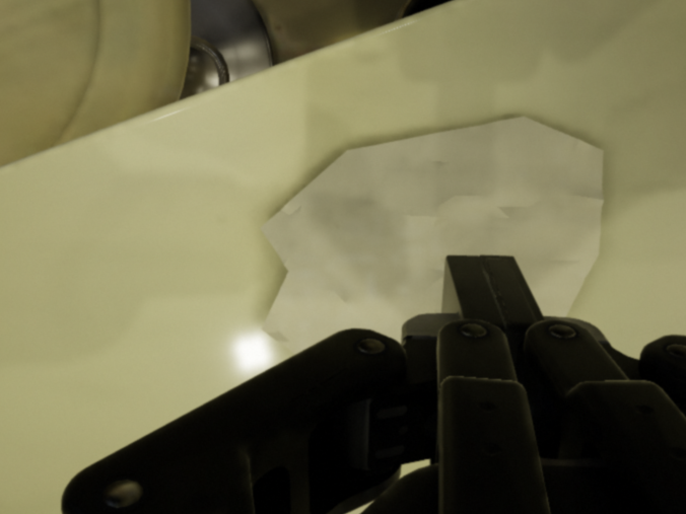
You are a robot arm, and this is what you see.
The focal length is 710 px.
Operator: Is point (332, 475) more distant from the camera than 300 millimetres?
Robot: No.
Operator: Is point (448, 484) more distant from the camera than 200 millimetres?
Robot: No.
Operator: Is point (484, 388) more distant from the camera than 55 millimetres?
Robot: Yes.
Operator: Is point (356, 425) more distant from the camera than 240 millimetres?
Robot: No.
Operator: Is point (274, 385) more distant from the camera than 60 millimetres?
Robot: Yes.
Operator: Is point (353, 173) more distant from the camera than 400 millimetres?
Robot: No.
